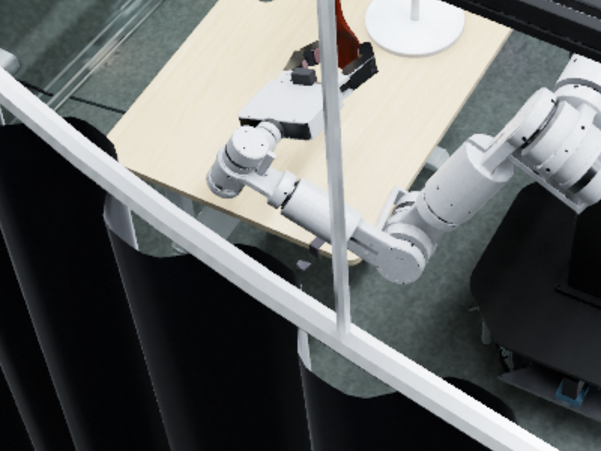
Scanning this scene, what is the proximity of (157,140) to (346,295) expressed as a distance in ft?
7.045

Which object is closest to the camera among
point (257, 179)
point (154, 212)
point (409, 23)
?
point (154, 212)

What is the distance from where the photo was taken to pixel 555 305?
130.32 inches

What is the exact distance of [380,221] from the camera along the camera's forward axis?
8.787 feet

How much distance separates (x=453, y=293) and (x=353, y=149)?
662 millimetres

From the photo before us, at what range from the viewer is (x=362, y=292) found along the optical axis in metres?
3.673

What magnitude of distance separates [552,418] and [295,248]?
735 mm

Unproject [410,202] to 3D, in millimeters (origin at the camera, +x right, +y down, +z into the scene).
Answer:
(189, -40, 2715)

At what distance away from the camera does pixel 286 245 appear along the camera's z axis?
12.360ft

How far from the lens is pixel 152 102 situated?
10.596ft

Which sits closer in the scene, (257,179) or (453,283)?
(257,179)

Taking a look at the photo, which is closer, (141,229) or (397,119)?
(397,119)

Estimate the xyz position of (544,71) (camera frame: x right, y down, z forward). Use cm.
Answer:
(62.9, -39.7, 406.9)

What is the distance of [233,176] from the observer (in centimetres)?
261.2

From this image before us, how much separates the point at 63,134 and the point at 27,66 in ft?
9.945

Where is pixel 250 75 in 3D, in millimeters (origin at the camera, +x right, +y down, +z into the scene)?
(-104, -309, 3262)

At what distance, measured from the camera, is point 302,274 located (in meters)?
3.713

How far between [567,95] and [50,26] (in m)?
2.137

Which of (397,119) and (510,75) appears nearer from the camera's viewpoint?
(397,119)

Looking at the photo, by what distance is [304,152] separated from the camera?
312.7cm

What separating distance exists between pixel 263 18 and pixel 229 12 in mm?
78

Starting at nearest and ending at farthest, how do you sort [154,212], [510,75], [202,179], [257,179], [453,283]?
1. [154,212]
2. [257,179]
3. [202,179]
4. [453,283]
5. [510,75]

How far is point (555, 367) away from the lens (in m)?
3.219
